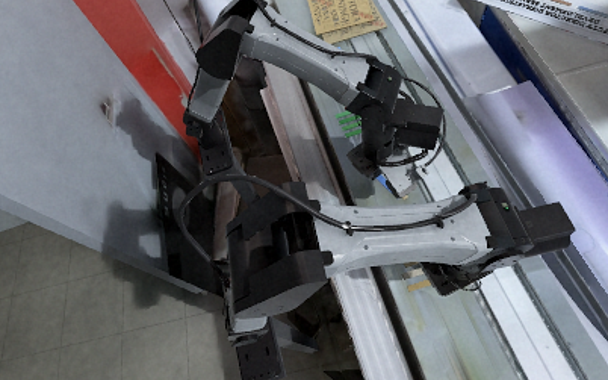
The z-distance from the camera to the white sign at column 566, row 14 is 958 millimeters.
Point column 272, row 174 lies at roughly 1788 millimeters from the camera.
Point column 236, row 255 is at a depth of 343 millimeters.
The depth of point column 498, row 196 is 383 millimeters.
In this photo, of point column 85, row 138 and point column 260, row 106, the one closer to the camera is point column 85, row 138.
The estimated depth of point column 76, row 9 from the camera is 1075 millimeters.
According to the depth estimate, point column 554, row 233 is 412 millimeters from the camera.
